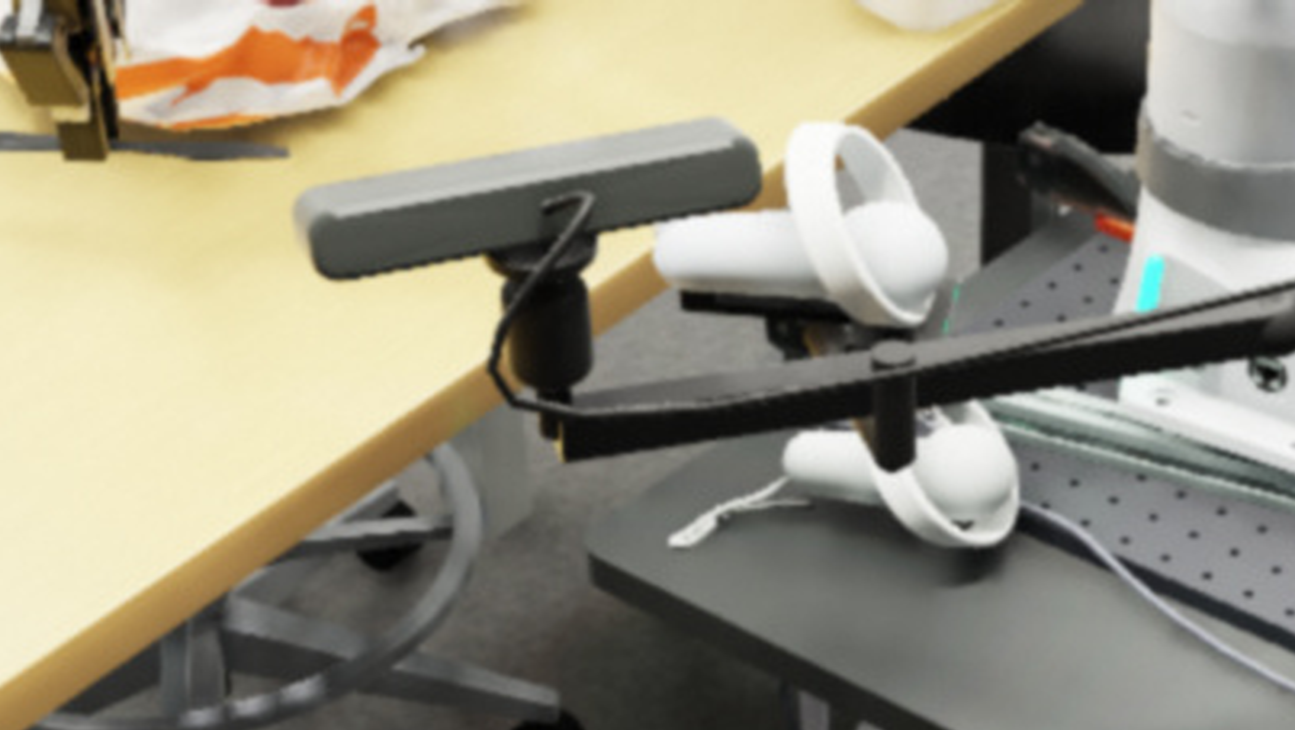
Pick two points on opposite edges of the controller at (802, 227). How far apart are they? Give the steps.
Physical span ≈ 7.5 cm
Endpoints: (790, 295), (823, 122)
Span in the image = √((823 − 790)² + (295 − 122)²) = 176 px
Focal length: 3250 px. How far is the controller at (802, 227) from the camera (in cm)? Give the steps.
Depth = focal length × physical span ÷ span in the image = 3250 × 7.5 ÷ 176 = 138.5 cm
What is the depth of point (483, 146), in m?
1.771
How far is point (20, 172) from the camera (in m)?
1.734
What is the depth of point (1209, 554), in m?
1.660
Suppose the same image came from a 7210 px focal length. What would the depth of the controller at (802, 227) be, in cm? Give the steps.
Depth = focal length × physical span ÷ span in the image = 7210 × 7.5 ÷ 176 = 307.2 cm
